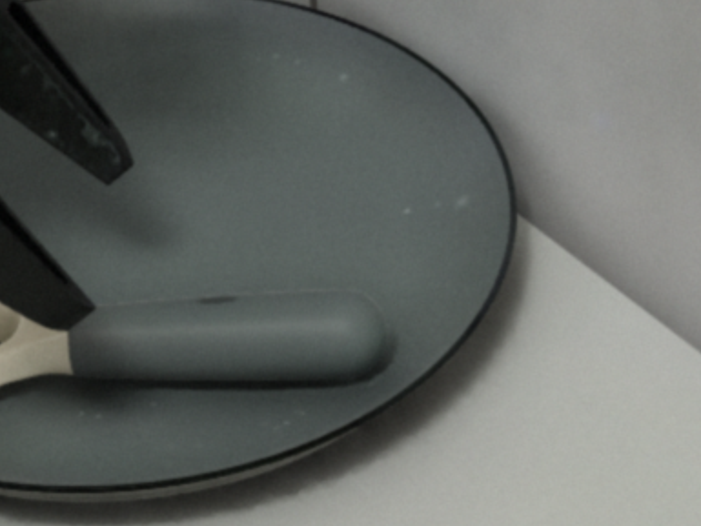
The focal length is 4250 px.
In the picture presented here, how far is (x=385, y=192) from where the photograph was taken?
1205 millimetres

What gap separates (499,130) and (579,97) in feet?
0.16

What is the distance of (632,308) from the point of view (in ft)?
3.86

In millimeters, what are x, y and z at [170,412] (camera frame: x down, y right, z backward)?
(40, -48, -1138)

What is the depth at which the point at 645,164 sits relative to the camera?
1150 mm

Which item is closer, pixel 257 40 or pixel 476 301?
pixel 476 301

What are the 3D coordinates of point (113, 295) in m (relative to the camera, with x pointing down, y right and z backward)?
(0.009, -0.066, -1.178)

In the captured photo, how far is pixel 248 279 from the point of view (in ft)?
3.88

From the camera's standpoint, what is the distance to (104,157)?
113.3 cm

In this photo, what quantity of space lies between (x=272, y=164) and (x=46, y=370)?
0.12m

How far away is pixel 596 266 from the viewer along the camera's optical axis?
1195 mm

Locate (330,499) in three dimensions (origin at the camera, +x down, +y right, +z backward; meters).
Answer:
(0.062, -0.005, -1.119)

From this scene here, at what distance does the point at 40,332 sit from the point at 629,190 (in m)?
0.17

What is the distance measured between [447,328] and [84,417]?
10.0 cm

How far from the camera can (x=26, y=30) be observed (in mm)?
1126

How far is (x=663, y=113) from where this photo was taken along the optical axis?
1132mm

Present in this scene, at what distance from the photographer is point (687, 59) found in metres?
1.11

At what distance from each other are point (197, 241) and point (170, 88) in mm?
70

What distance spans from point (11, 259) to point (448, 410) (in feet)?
0.48
